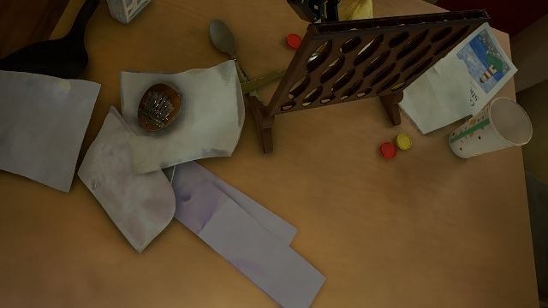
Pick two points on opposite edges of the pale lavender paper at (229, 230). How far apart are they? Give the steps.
Actual span ≈ 26.0 cm
Opposite edges: (176, 187), (313, 299)
Span in pixels = sqrt((313 - 176)^2 + (299 - 187)^2) = 177 px
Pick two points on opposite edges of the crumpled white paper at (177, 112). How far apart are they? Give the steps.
Actual span ≈ 17.3 cm
Opposite edges: (125, 123), (243, 99)
Span in pixels = sqrt((243 - 125)^2 + (123 - 99)^2) = 120 px
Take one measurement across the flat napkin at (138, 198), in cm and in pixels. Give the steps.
Actual span ≈ 15.7 cm
Opposite edges: (95, 139), (162, 230)
Span in pixels = sqrt((162 - 95)^2 + (230 - 139)^2) = 113 px
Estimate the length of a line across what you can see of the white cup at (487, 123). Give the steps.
Actual span ≈ 7.6 cm
Opposite edges: (484, 108), (494, 150)
Span in pixels = sqrt((494 - 484)^2 + (150 - 108)^2) = 43 px
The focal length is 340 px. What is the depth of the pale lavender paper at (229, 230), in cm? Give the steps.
Depth = focal length * actual span / span in pixels = 340 * 26.0 / 177 = 49.9 cm
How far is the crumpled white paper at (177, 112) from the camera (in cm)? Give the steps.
Depth = focal length * actual span / span in pixels = 340 * 17.3 / 120 = 49.0 cm
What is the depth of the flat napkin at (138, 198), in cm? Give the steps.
Depth = focal length * actual span / span in pixels = 340 * 15.7 / 113 = 47.2 cm
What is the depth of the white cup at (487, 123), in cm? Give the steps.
Depth = focal length * actual span / span in pixels = 340 * 7.6 / 43 = 60.1 cm
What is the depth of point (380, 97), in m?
0.660
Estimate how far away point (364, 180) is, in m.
0.594
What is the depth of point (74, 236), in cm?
45.0
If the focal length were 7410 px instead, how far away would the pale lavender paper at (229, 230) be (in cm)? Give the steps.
Depth = focal length * actual span / span in pixels = 7410 * 26.0 / 177 = 1088.5 cm
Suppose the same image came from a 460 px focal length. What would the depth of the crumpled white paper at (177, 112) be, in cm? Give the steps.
Depth = focal length * actual span / span in pixels = 460 * 17.3 / 120 = 66.3 cm
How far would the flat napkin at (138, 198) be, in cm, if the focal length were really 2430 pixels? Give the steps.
Depth = focal length * actual span / span in pixels = 2430 * 15.7 / 113 = 337.6 cm
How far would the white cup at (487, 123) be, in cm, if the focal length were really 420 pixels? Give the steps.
Depth = focal length * actual span / span in pixels = 420 * 7.6 / 43 = 74.2 cm
